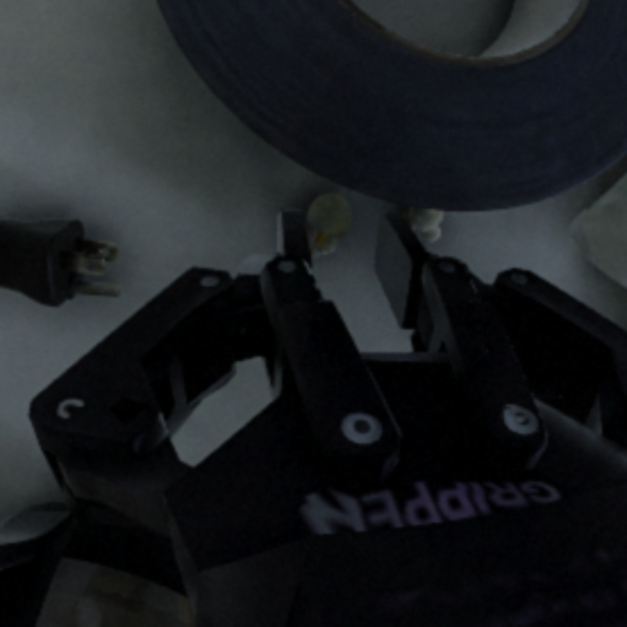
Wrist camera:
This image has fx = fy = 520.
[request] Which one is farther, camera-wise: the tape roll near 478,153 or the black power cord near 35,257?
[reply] The black power cord.
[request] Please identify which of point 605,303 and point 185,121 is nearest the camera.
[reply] Point 185,121.
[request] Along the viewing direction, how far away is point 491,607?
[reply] Around 3.7 cm.
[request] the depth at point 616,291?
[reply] Around 20.1 cm.
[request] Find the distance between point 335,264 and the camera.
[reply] Around 18.6 cm.
